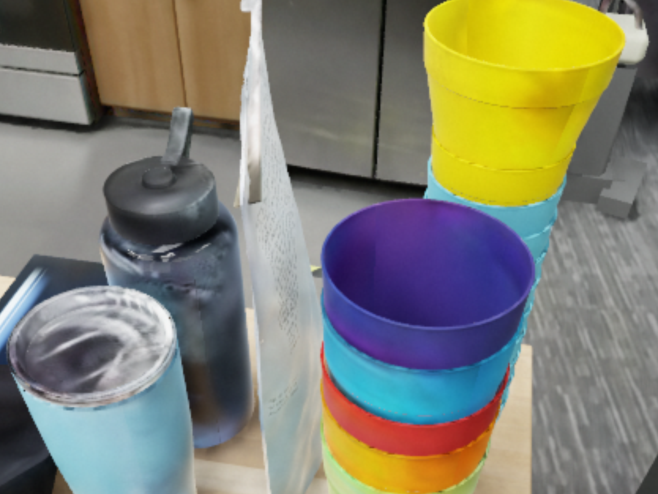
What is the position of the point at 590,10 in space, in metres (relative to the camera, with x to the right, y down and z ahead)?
(0.120, -0.105, 0.366)

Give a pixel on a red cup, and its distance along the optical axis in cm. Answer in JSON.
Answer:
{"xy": [434, 444], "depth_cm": 31.9}

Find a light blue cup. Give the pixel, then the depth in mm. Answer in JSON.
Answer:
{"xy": [441, 385], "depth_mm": 296}

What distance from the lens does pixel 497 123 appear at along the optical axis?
0.332m

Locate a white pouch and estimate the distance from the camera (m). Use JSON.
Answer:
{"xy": [276, 289], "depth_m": 0.395}

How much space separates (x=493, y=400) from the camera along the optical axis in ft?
1.059

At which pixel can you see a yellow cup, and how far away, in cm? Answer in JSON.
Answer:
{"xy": [491, 89], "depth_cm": 32.2}

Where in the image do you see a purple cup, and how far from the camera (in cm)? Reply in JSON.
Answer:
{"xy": [426, 254], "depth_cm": 36.1}

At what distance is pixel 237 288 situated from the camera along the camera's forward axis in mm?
486

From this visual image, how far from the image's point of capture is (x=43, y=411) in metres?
0.364

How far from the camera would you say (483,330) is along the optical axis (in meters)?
0.283

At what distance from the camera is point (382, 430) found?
317mm

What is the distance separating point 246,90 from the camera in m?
0.395

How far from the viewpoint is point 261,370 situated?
39.6 centimetres
